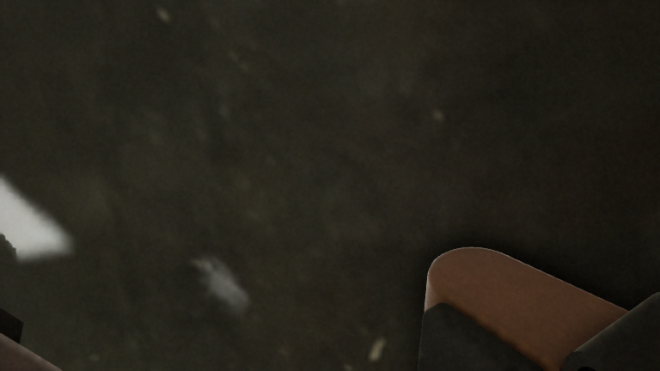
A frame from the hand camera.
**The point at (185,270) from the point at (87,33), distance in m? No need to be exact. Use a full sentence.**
The point at (87,33) lies at a distance from the point at (185,270) of about 0.05 m.

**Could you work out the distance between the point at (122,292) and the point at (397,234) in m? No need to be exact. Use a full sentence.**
The straight-line distance between the point at (122,292) and the point at (397,234) is 0.06 m.

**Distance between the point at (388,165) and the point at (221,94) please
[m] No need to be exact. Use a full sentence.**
A string stretched from the point at (388,165) to the point at (221,94) would measure 0.03 m.

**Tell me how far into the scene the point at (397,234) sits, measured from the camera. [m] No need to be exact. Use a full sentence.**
Relative to the camera, the point at (397,234) sits at a depth of 0.13 m.

